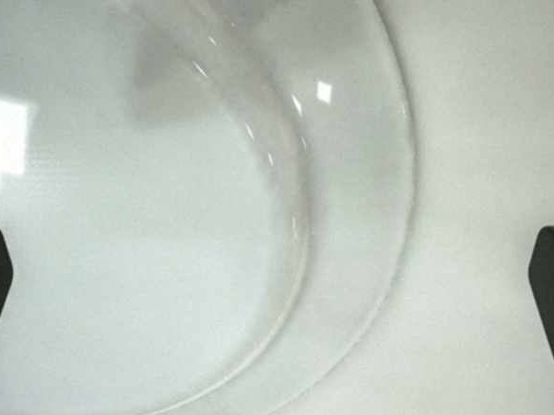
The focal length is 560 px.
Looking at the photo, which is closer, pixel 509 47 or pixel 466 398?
pixel 509 47

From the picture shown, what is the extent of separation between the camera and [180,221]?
0.401 ft

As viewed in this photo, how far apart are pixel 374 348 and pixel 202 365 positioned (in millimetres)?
48

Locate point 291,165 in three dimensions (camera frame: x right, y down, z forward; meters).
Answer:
(0.003, -0.009, 0.117)

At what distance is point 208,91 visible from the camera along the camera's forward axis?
10.6 cm

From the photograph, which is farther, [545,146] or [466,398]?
[466,398]

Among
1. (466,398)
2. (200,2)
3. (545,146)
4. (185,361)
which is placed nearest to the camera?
(200,2)

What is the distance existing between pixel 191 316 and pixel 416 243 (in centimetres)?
5.8

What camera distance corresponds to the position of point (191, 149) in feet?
0.37

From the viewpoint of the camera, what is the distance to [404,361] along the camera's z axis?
0.16 m

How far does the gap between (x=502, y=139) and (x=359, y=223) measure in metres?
0.04

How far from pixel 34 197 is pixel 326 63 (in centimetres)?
6.7

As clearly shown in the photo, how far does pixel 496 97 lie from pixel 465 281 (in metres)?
0.05

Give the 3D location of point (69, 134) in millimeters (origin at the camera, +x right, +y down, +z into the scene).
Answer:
(-41, -15, 112)

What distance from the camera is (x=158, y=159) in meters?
0.11

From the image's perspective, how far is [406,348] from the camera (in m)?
0.16

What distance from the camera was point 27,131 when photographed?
0.368ft

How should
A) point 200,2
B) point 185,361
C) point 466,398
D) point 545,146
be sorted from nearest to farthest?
1. point 200,2
2. point 545,146
3. point 185,361
4. point 466,398

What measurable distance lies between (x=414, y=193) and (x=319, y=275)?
0.098 ft

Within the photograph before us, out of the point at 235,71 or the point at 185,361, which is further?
the point at 185,361

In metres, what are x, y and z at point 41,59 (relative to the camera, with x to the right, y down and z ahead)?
(-0.043, -0.027, 0.104)

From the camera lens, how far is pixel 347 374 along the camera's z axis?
0.538 feet

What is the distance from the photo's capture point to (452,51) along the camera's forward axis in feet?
0.37
